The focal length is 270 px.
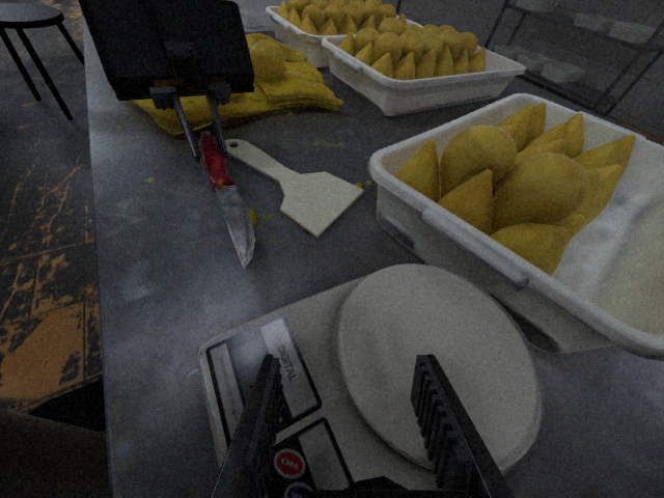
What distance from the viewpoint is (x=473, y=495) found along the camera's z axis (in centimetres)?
7.1

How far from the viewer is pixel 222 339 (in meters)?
0.188

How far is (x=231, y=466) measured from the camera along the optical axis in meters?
0.070

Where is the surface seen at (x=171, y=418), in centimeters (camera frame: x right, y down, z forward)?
(-10.9, 11.6, 18.6)

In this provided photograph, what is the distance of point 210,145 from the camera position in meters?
0.318

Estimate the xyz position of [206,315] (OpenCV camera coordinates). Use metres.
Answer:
(-0.108, 0.058, 0.235)

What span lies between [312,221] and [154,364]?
19.7 centimetres

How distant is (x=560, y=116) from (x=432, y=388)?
54.3 centimetres

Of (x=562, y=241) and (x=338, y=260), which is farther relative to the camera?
(x=338, y=260)

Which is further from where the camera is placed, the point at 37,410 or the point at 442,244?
the point at 37,410

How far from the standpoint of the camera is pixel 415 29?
23.58 inches

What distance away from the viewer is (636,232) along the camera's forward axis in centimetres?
34.7

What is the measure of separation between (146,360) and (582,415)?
0.346 meters

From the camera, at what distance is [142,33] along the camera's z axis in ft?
0.872

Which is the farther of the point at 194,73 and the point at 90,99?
the point at 90,99

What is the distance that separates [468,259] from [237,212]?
21.8 centimetres

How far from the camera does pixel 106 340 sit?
0.213m

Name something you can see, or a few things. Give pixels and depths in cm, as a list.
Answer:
- red handled knife (220, 184): 27.5 cm
- dumpling (559, 184): 20.9 cm
- white plastic spatula (319, 200): 34.1 cm
